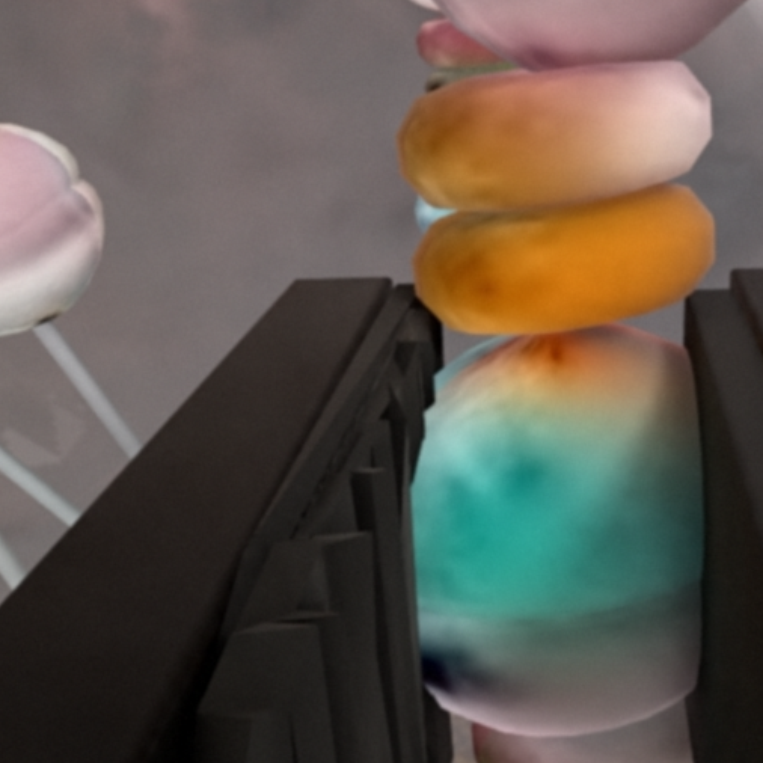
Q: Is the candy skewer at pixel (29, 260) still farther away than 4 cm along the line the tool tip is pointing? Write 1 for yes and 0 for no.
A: 1
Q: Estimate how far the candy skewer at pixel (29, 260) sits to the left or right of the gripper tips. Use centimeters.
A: left by 7.2
